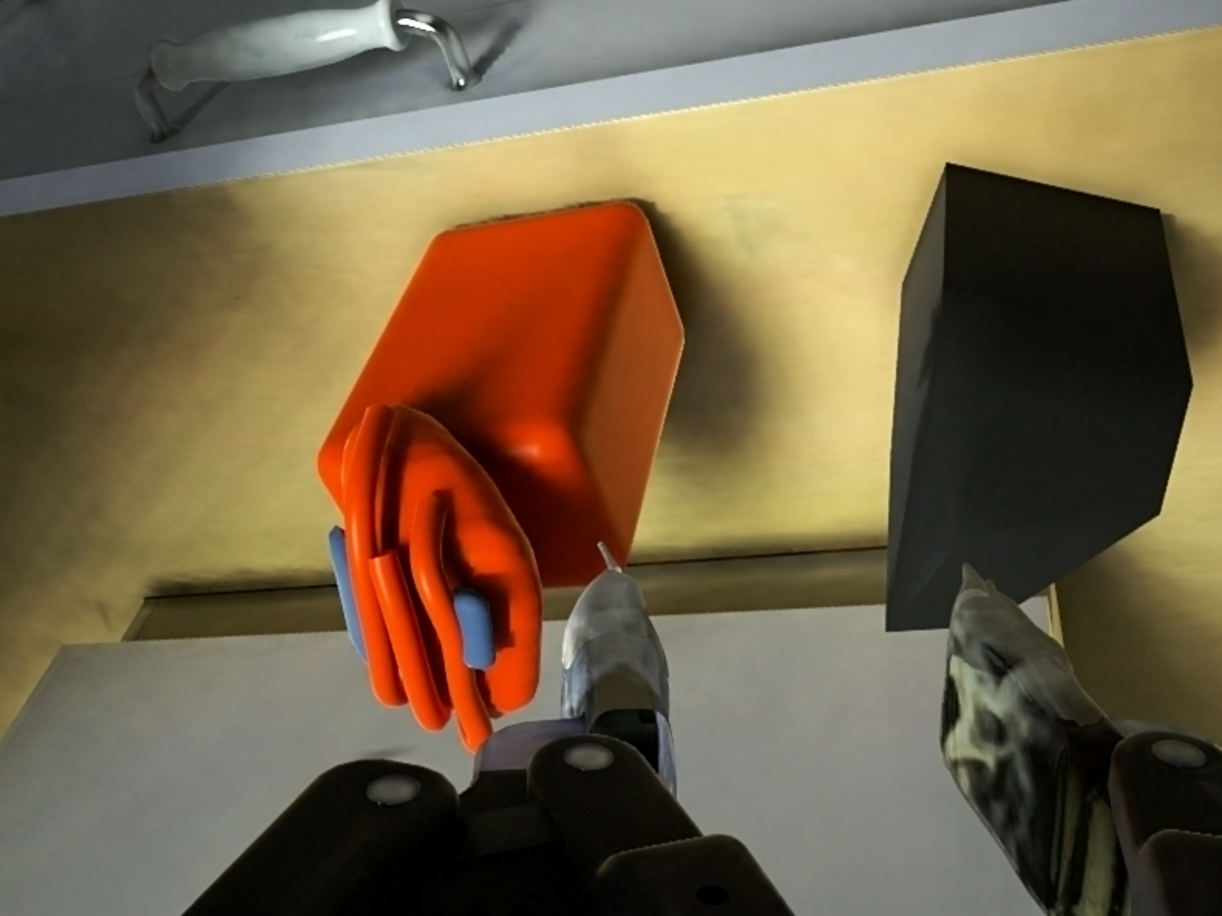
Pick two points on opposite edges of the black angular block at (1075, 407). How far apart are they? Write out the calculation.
Real size: about 6.9 cm
Edges: (894, 395), (1186, 415)
Size in the image = sqrt((1186 - 894)^2 + (415 - 395)^2) = 293 px
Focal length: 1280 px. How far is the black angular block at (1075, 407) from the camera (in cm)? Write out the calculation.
Depth = focal length * real size / size in the image = 1280 * 6.9 / 293 = 30.1 cm
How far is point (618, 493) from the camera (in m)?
0.328
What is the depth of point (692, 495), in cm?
45.4
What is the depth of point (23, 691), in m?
0.645
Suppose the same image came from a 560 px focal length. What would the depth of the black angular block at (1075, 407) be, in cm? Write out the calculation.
Depth = focal length * real size / size in the image = 560 * 6.9 / 293 = 13.2 cm
